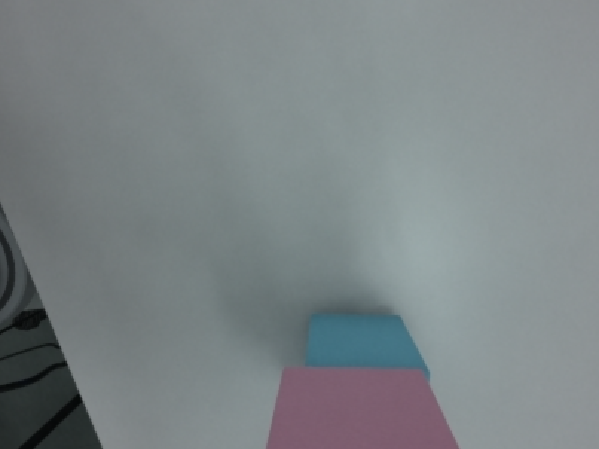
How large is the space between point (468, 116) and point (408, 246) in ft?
0.272

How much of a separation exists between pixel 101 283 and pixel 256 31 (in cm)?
18.3

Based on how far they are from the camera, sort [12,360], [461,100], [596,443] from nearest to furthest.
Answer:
[461,100]
[596,443]
[12,360]

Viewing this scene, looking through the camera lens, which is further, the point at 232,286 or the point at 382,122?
the point at 232,286

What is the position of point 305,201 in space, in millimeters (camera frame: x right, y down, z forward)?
(6, -13, 188)

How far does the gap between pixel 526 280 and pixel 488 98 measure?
11.6 cm

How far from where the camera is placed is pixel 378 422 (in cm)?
9.5

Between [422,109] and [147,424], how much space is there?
0.287 meters

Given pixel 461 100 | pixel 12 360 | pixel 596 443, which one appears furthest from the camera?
pixel 12 360

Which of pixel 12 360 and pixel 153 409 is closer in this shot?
pixel 153 409

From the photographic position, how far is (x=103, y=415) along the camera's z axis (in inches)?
8.93

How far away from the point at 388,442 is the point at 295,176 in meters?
0.141

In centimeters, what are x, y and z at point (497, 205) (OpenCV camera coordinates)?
(12.4, -1.0, 17.5)

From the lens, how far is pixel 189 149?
0.190 metres

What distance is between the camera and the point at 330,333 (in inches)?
6.70

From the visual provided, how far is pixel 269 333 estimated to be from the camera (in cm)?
20.4

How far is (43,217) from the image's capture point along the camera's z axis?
207 millimetres

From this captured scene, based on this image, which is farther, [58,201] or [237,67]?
[58,201]

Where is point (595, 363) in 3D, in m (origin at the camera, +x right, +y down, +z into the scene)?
(0.206, 0.097, 0.183)

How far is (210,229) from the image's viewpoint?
0.197 meters

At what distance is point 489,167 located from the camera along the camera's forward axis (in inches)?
6.80

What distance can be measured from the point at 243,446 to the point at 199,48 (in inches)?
10.57

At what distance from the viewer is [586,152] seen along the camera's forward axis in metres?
0.166
